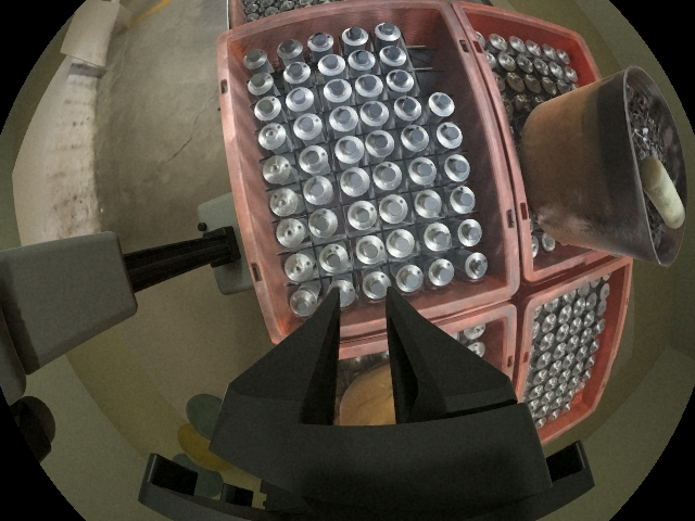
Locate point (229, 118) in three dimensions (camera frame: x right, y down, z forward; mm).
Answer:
(-124, -150, 220)

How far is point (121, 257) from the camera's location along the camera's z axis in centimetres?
34.2

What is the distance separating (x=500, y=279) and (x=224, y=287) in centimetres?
115.9

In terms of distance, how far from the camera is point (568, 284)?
253mm

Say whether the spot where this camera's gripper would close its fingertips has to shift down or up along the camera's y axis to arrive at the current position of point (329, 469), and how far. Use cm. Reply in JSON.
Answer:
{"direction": "down", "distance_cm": 2.2}

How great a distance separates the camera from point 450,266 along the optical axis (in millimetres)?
287

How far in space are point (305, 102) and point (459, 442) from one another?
312mm

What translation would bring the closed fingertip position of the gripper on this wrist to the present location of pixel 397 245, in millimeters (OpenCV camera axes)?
(48, -33, 152)

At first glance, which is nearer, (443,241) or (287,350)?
(287,350)

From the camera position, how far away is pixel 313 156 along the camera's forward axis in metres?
0.255

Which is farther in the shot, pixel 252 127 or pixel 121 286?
pixel 121 286

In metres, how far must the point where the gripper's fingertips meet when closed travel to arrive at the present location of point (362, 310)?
0.184

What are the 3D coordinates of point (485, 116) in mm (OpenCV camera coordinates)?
(151, -157, 218)

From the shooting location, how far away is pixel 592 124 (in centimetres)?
12.8

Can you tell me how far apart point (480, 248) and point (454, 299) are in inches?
3.79

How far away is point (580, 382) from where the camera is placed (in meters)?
0.348

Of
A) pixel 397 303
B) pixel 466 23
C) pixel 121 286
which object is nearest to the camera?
pixel 397 303

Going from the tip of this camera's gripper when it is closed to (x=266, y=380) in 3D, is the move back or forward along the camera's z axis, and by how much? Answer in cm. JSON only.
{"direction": "back", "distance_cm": 7.0}

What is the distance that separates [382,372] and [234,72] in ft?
1.310

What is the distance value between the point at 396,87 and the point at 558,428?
71.2 cm

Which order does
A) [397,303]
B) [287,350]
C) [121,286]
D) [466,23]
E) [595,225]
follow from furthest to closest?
[121,286]
[466,23]
[595,225]
[397,303]
[287,350]

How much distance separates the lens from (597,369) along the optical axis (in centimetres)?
32.4

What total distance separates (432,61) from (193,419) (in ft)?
6.961

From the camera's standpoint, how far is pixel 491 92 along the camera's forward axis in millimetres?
214

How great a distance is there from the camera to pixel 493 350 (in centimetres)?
30.7

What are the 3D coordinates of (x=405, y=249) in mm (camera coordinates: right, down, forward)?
(64, -13, 275)

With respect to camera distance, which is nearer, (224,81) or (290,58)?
(224,81)
